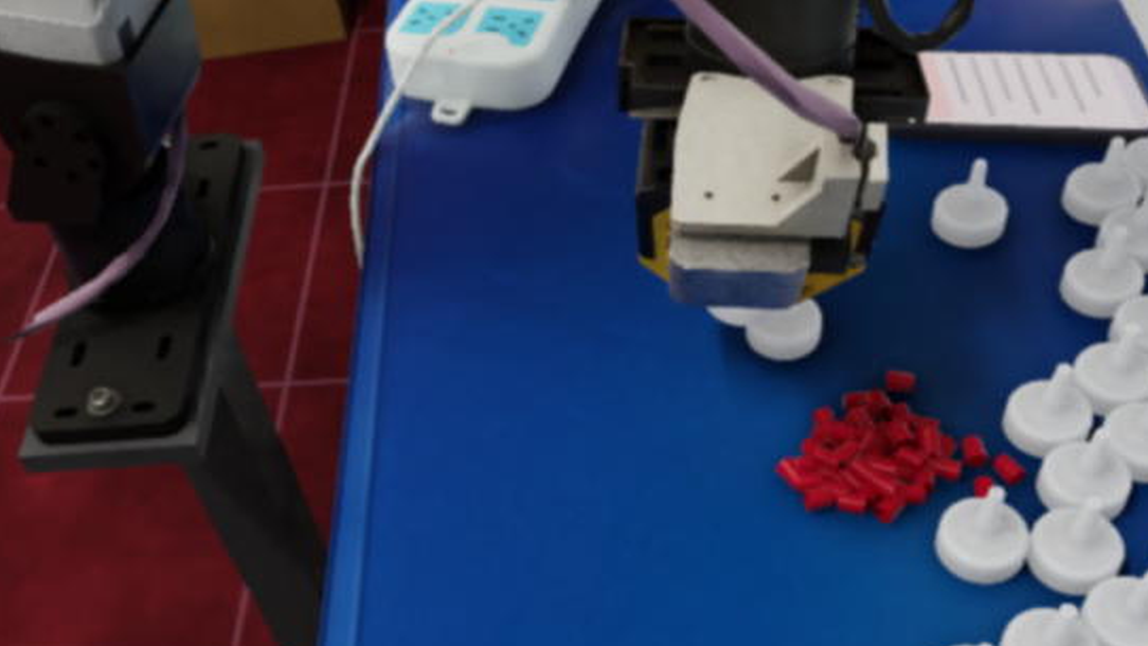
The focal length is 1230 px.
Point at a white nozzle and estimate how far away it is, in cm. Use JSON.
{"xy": [992, 549], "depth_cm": 45.0}
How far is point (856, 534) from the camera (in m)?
0.475
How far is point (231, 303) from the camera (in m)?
0.598
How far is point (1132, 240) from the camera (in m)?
0.538
